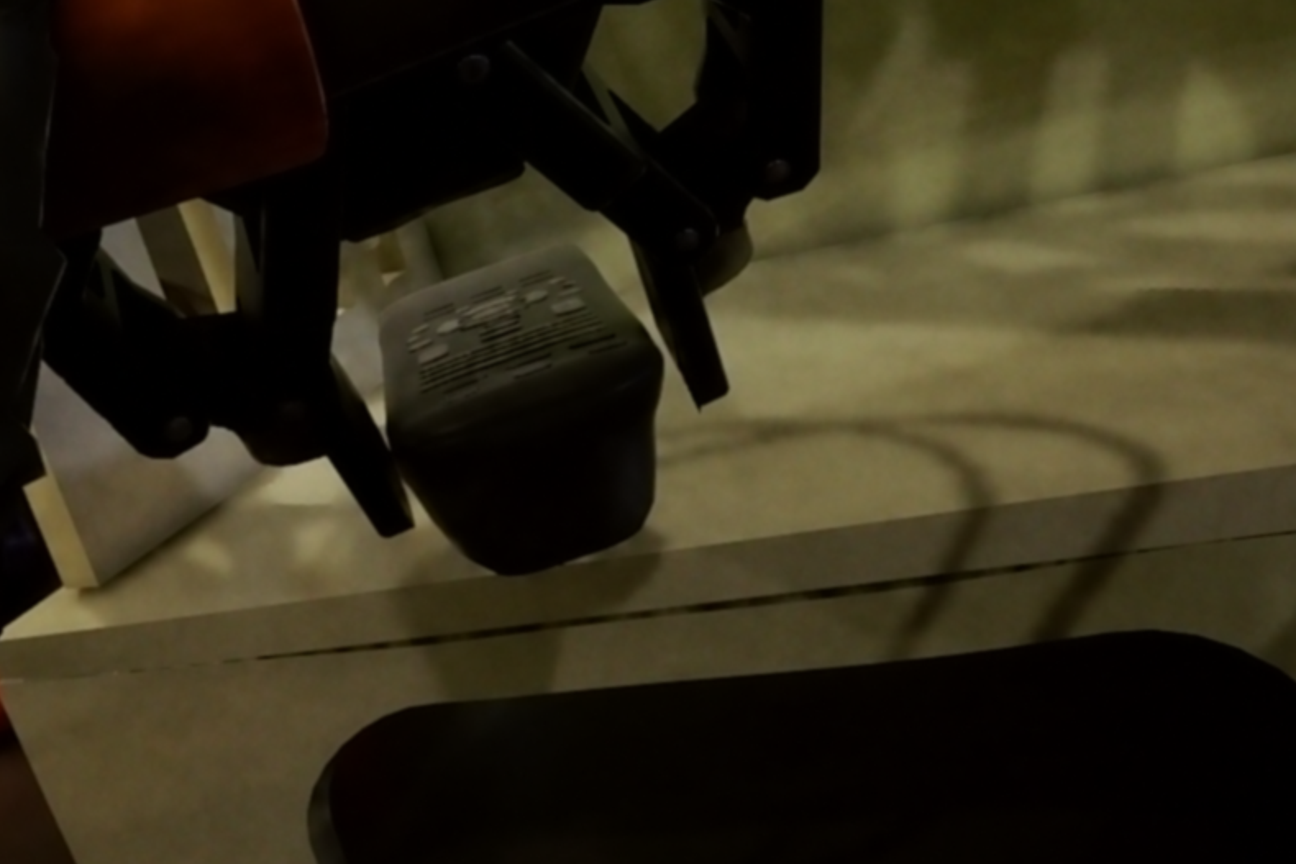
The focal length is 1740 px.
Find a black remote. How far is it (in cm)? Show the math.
Pixel: (496, 413)
Edges: (393, 458), (664, 368)
Apparent size = sqrt((664 - 393)**2 + (458 - 368)**2) = 286 px
Real size ~ 4.9 cm
Depth = focal length * real size / apparent size = 1740 * 4.9 / 286 = 29.8 cm
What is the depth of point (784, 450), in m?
0.41
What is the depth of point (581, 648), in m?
0.39
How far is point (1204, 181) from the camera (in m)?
0.54
